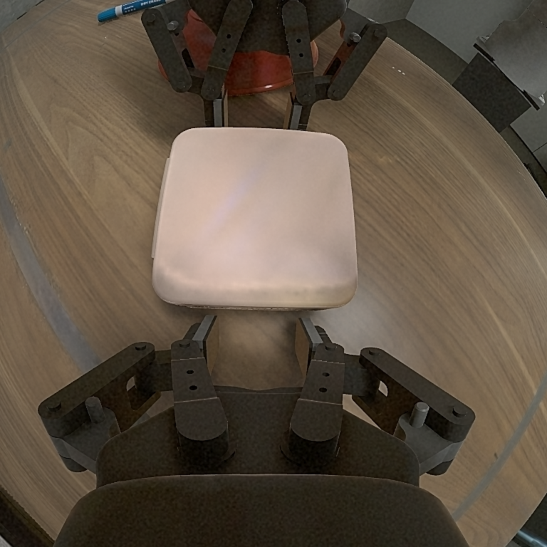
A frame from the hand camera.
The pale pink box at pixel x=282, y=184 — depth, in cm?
That's 12.7 cm.
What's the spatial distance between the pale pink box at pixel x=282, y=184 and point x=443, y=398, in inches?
I'd say 4.5 in.
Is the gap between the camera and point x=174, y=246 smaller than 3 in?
no
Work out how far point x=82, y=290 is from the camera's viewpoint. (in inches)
I'd estimate 6.3 in.
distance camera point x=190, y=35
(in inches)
Roughly 6.1 in.
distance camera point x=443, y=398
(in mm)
Maybe 71 mm.
